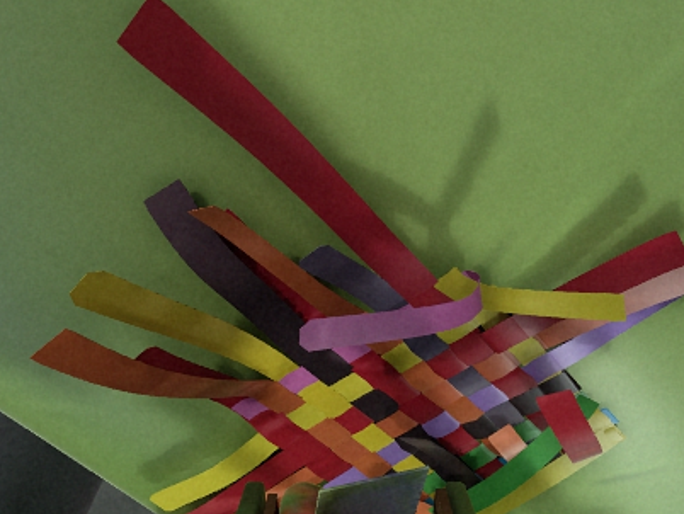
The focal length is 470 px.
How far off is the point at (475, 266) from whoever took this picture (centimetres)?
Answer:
approx. 17.5 centimetres
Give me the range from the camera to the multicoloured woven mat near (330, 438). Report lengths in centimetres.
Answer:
approx. 21.8 centimetres
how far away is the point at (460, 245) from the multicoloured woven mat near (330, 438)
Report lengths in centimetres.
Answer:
approx. 11.0 centimetres
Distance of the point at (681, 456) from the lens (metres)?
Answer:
approx. 0.233 metres
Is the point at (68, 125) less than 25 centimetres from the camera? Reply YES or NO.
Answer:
YES
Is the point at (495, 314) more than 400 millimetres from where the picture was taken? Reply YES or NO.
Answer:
NO
